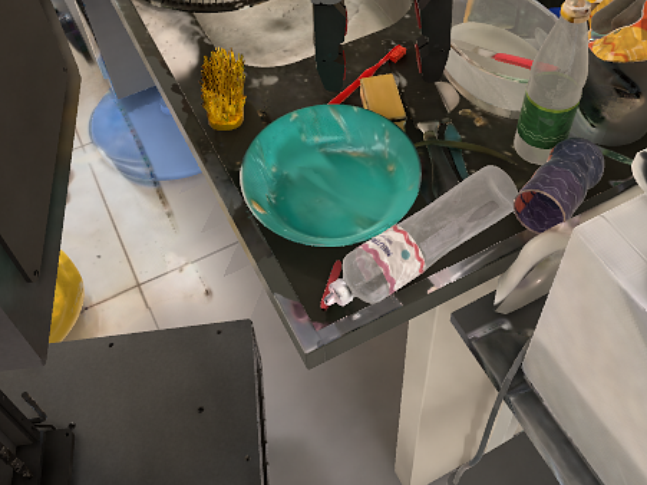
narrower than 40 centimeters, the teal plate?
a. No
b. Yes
b.
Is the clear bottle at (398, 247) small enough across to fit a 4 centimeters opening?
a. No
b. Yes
a.
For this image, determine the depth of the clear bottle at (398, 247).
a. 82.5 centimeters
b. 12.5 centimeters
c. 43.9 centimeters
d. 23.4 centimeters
a.
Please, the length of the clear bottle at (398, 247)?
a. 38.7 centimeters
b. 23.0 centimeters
b.
